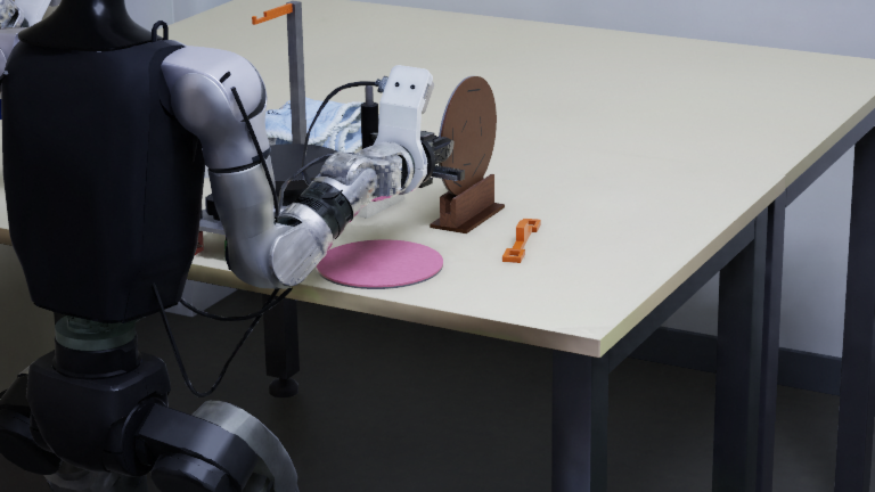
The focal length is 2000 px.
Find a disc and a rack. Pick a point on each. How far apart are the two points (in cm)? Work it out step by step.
Disc: at (387, 260), depth ≈ 229.5 cm
Rack: at (472, 201), depth ≈ 241.9 cm
Gap in the image plane ≈ 12.2 cm
Depth gap = 241.9 - 229.5 = 12.4 cm
Distance = √(gap in the image plane² + depth gap²) = √(12.2² + 12.4²) = 17.4 cm
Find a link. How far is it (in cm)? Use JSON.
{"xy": [525, 227], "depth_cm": 234.5}
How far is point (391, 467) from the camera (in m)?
3.509
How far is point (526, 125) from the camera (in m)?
2.793
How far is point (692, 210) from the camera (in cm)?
245.4
